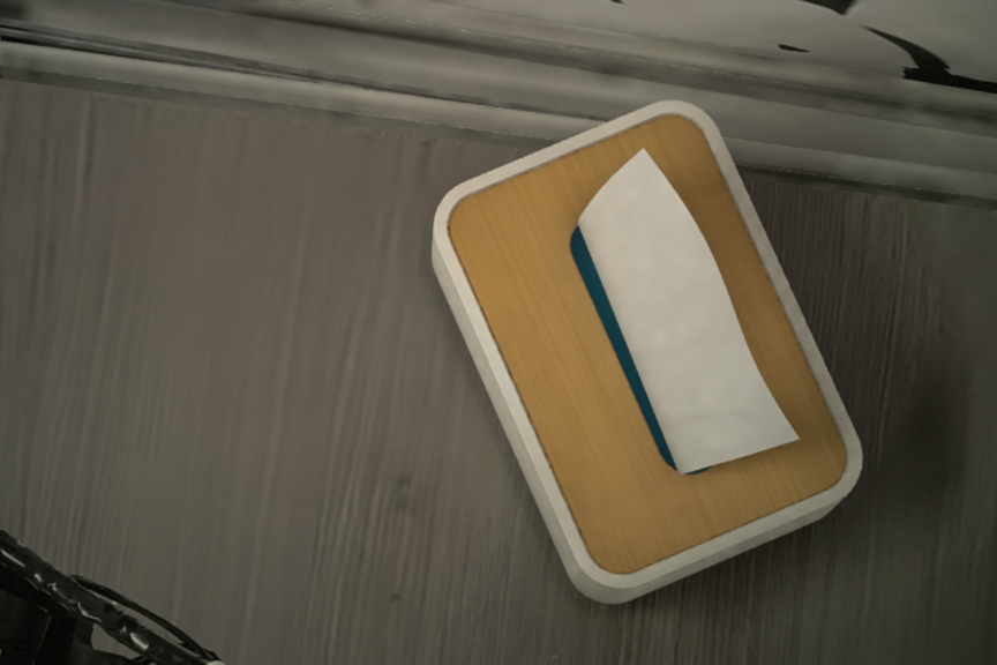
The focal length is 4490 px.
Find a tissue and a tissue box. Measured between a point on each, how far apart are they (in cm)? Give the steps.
Tissue: at (691, 365), depth ≈ 180.3 cm
Tissue box: at (472, 328), depth ≈ 183.1 cm
Gap across the image ≈ 8.9 cm
Depth gap = 183.1 - 180.3 = 2.8 cm
Total distance = √(gap across the image² + depth gap²) = √(8.9² + 2.8²) = 9.3 cm
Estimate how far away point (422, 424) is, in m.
1.88
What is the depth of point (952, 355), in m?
1.89
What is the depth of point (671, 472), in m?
1.82
